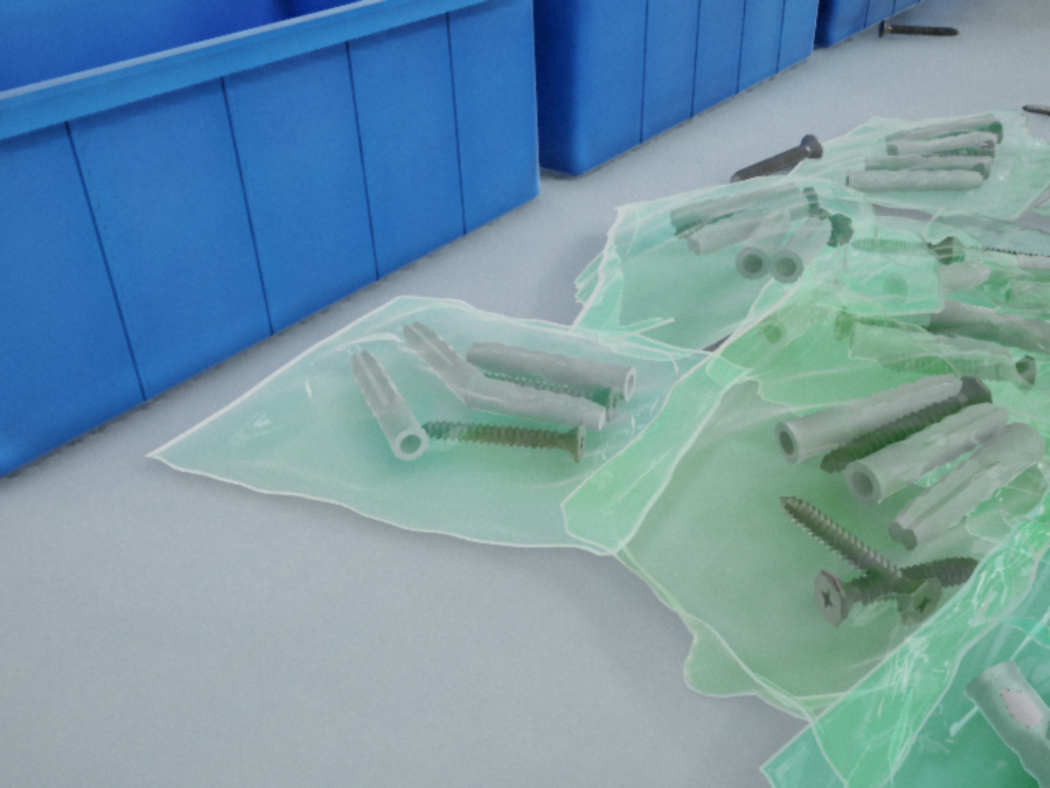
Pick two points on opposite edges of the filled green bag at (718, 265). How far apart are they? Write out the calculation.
Actual size: about 5.7 cm
Edges: (574, 296), (881, 232)
Size in the image = sqrt((881 - 574)^2 + (296 - 232)^2) = 314 px
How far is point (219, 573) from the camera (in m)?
0.128
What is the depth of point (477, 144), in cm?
21.0
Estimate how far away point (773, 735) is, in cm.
10.2
